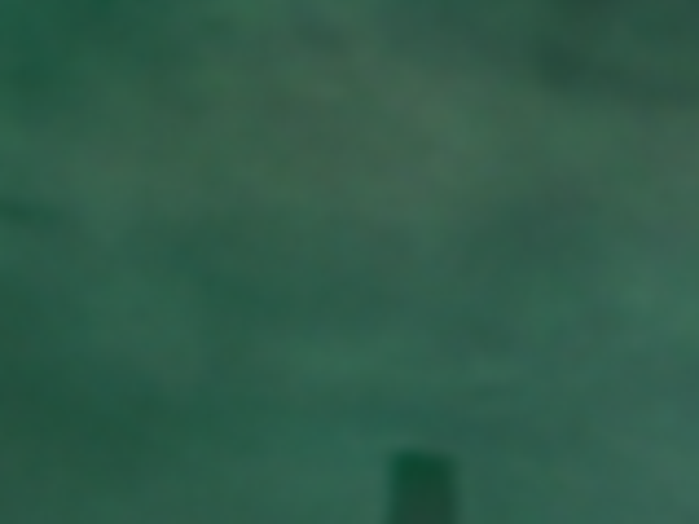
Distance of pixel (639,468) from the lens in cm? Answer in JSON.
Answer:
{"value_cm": 78.5}
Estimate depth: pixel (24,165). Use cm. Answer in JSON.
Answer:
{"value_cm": 79.0}
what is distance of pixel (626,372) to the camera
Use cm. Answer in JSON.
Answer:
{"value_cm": 79.1}
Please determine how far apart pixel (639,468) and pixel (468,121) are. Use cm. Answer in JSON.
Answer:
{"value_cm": 6.1}
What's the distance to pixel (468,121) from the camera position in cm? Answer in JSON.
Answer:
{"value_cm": 80.4}
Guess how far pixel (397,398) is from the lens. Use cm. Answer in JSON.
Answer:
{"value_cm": 78.3}
